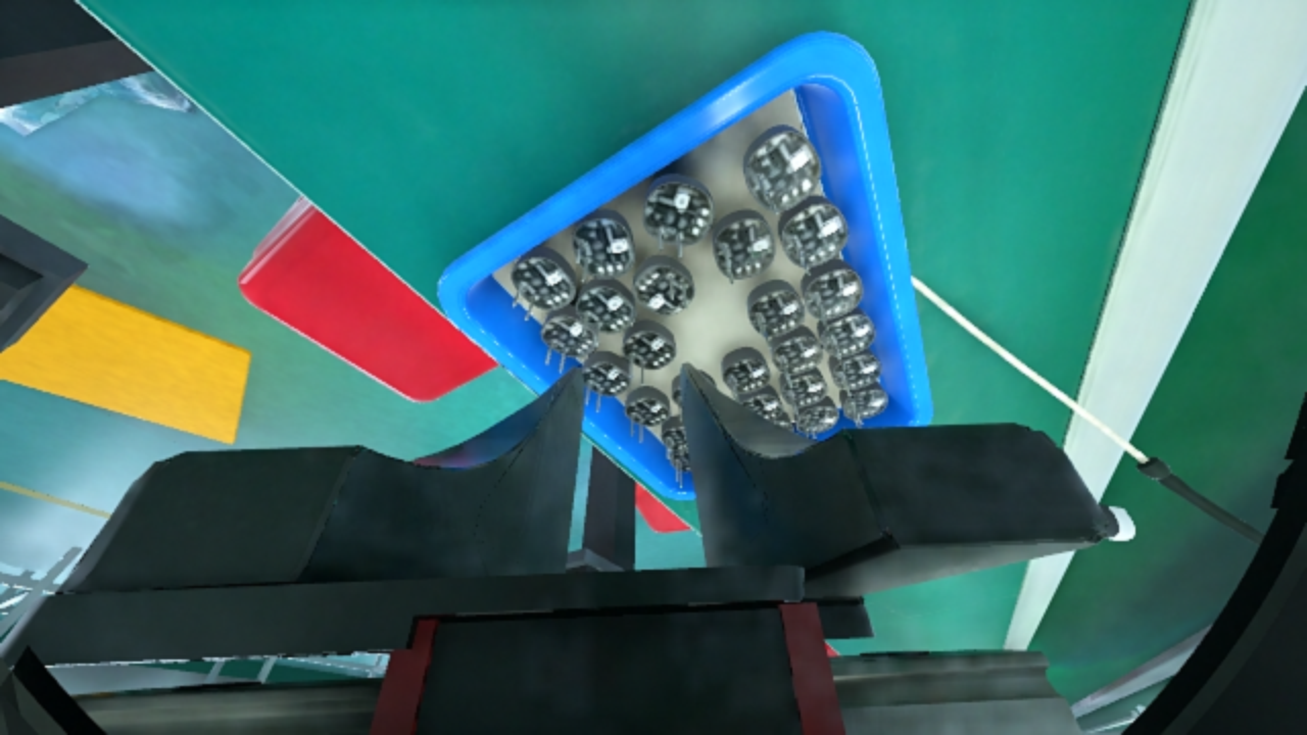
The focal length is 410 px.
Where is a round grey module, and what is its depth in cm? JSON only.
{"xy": [642, 352], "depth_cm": 20.8}
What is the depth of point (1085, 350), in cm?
23.2
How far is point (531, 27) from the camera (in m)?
0.129
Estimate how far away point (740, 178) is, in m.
0.159
